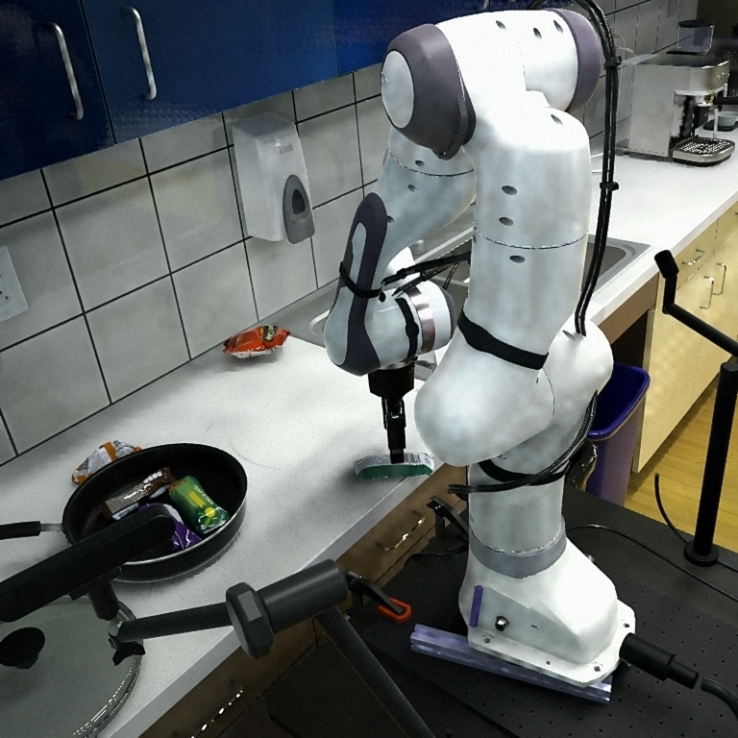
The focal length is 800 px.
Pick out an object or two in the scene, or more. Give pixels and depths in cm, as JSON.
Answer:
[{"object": "dispenser", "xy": [293, 192], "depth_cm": 165.2}]

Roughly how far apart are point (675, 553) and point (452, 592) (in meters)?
0.340

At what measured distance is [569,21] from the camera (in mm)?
739

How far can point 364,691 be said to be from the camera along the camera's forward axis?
101.4 centimetres

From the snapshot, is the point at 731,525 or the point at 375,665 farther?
the point at 731,525

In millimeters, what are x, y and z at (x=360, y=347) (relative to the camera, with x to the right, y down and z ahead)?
(-10, -27, 1007)

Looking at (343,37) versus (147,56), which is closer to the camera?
(147,56)

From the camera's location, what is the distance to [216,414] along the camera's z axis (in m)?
1.509

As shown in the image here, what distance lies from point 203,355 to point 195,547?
67.7 centimetres

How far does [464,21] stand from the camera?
718mm

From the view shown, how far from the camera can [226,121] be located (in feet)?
5.260

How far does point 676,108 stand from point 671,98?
0.183 ft

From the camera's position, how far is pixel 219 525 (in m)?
1.222

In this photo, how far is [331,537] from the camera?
1188mm

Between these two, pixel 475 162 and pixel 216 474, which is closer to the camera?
pixel 475 162

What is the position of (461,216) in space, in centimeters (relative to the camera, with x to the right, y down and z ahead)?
(27.0, -44.3, 231.7)

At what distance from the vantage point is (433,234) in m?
2.197

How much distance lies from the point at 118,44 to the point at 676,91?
2002 mm
